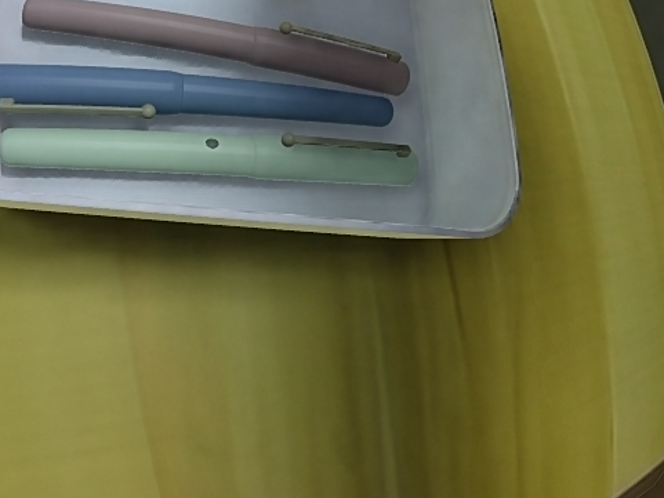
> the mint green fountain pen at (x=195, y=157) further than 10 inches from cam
Nope
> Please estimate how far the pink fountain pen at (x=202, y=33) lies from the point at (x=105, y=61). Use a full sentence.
Measured in 3D, the distance from the pink fountain pen at (x=202, y=33) to the point at (x=105, y=61) is 1.3 inches.
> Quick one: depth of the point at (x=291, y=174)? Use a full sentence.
Seen from the camera, the point at (x=291, y=174) lies at a depth of 6.4 inches.
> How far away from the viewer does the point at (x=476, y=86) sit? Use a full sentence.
The z-distance from the camera to the point at (x=476, y=86) is 6.9 inches.
